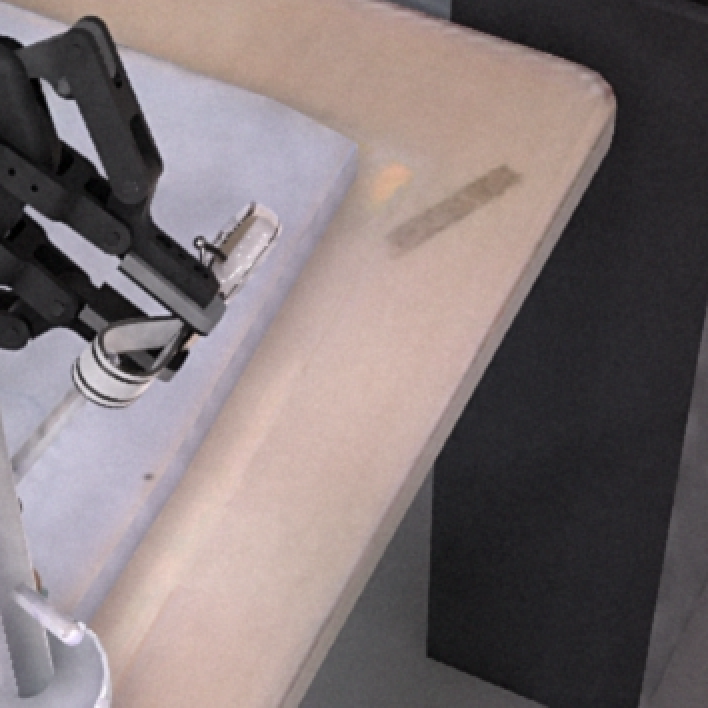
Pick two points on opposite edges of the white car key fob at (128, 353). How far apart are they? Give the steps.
True span ≈ 2.2 cm
Endpoints: (103, 328), (153, 378)
Apparent span = √((153 - 103)² + (378 - 328)²) = 71 px
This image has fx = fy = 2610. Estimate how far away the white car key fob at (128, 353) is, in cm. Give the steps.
Distance from the camera = focal length · true span / apparent span = 2610 · 2.2 / 71 = 80.9 cm
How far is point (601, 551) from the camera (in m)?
1.472
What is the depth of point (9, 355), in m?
1.034
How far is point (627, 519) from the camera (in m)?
1.436
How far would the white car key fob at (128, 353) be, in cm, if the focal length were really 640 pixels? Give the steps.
Distance from the camera = focal length · true span / apparent span = 640 · 2.2 / 71 = 19.8 cm
